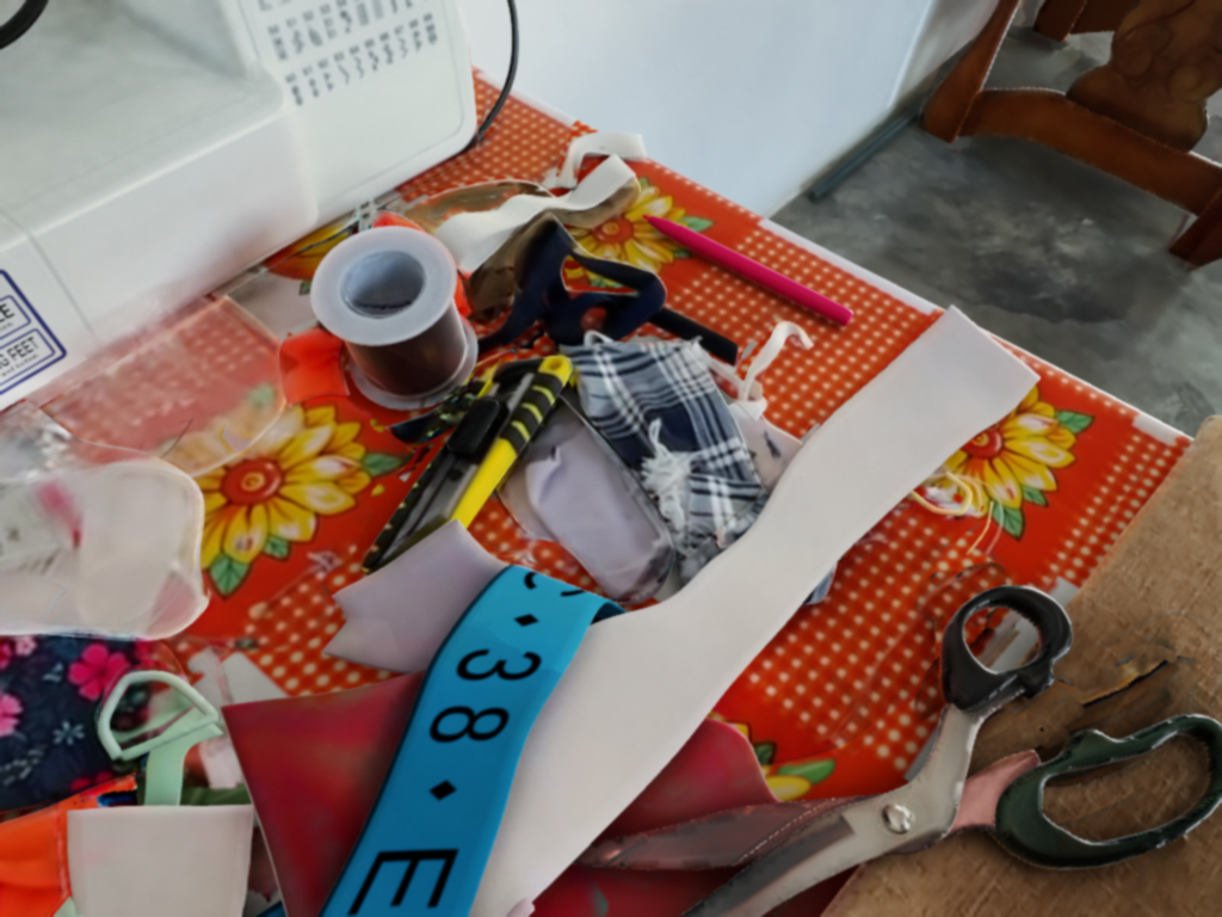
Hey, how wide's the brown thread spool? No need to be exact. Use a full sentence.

The real width of the brown thread spool is roughly 5 centimetres.

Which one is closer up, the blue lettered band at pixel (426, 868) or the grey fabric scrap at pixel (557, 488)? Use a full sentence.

Of the blue lettered band at pixel (426, 868) and the grey fabric scrap at pixel (557, 488), the camera is closer to the blue lettered band.

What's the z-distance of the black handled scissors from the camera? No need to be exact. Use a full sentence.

The black handled scissors lie at roughly 26 centimetres from the camera.

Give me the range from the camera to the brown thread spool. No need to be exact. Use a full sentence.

The image puts the brown thread spool at a depth of 33 centimetres.

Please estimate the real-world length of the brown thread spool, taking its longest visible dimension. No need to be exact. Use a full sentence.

Measured along its longest side, the brown thread spool is about 8 centimetres.

